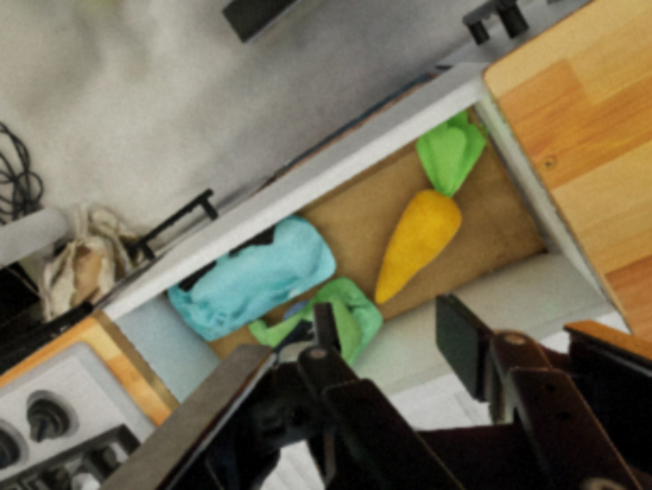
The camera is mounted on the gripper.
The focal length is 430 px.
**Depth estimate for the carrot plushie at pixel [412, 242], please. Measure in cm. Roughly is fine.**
33

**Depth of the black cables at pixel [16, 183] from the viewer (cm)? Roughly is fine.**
95

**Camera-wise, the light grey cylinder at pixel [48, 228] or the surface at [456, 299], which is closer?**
surface at [456, 299]

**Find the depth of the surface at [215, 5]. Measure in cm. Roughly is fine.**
75

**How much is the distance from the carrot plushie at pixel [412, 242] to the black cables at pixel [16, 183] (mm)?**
1010

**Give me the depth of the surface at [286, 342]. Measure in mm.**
361

